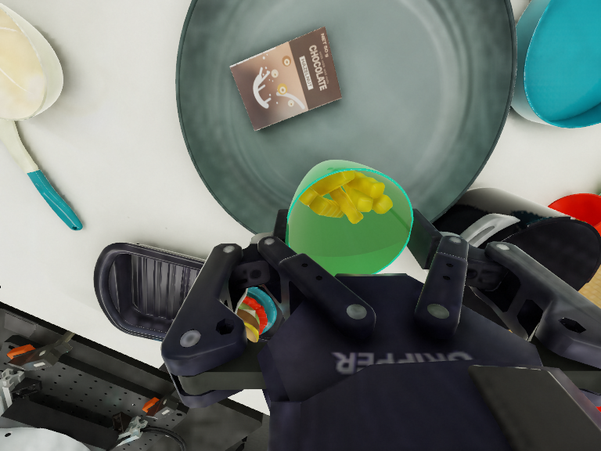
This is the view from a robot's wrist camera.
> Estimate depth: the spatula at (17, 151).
Around 9.4 in.
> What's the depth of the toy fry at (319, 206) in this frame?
Depth: 7.0 in.
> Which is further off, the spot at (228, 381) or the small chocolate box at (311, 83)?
The small chocolate box at (311, 83) is further.
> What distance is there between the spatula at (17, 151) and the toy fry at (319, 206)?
Approximately 11.6 in.
